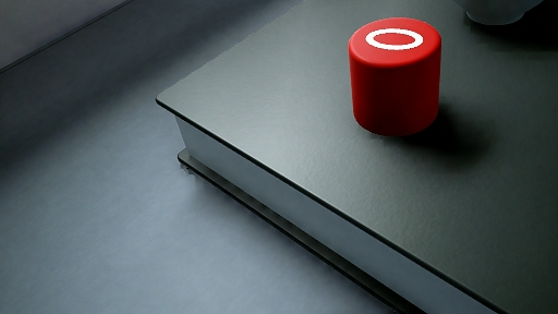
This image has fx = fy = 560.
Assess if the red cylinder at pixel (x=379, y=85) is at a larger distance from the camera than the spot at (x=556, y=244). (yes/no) yes
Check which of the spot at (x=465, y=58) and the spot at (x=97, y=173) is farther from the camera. spot at (x=97, y=173)
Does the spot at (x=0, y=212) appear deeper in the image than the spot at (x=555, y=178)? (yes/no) yes
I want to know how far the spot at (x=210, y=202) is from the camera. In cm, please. 22.0
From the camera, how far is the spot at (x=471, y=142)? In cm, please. 17.2
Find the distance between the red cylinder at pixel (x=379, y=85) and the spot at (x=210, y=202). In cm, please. 8.8
